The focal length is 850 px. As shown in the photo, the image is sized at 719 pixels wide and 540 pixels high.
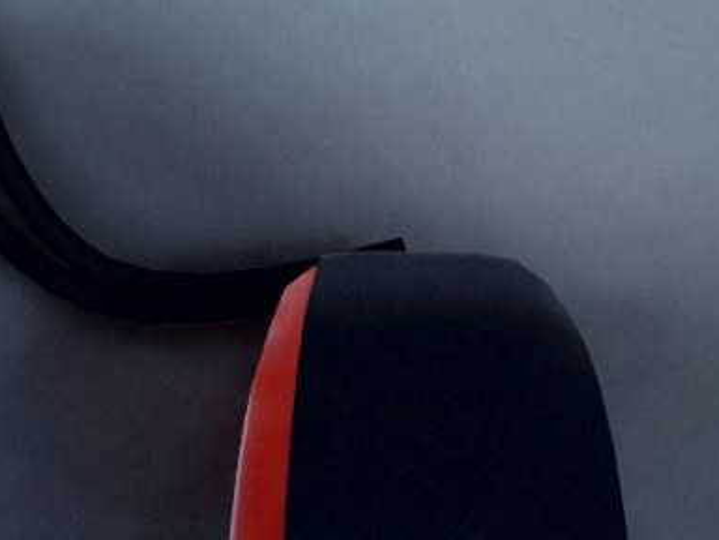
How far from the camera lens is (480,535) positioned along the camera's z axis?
2.78 inches

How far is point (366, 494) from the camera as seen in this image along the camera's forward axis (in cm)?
7.2

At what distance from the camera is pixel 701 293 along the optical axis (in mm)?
137

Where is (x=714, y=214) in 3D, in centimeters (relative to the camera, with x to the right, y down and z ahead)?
(5.6, -0.9, 13.4)

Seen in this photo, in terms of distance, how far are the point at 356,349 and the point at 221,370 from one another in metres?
0.065

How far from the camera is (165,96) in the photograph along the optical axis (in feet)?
0.430

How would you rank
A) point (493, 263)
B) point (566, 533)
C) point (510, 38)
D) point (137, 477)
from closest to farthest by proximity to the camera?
point (566, 533)
point (493, 263)
point (510, 38)
point (137, 477)

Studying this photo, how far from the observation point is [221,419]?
0.478 feet

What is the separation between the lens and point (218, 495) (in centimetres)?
15.0

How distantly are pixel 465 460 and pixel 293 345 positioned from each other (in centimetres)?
2.2

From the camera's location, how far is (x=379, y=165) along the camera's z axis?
0.133m

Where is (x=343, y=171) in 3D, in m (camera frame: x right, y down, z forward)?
(-0.003, -0.015, 0.134)

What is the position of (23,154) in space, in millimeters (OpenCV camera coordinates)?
(-53, -18, 134)

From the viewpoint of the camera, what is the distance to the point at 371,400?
3.07 inches

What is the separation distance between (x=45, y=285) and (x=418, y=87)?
6.5 cm

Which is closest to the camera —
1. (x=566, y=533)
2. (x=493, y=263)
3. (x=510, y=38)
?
(x=566, y=533)

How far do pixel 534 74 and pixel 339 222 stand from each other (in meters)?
0.038

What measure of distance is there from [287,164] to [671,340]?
0.069 metres

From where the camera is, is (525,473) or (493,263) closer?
(525,473)

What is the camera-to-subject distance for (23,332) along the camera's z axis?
142mm

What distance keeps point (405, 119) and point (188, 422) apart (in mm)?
63

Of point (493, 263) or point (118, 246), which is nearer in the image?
point (493, 263)

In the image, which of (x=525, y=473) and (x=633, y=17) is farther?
(x=633, y=17)
